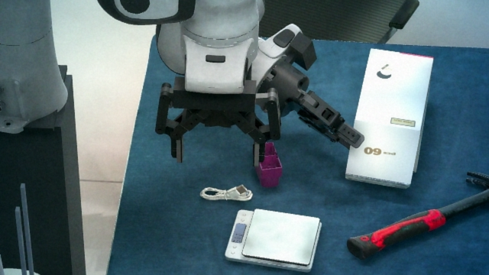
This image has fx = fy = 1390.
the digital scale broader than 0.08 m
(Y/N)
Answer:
Y
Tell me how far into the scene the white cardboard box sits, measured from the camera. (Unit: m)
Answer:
Roughly 2.08 m.
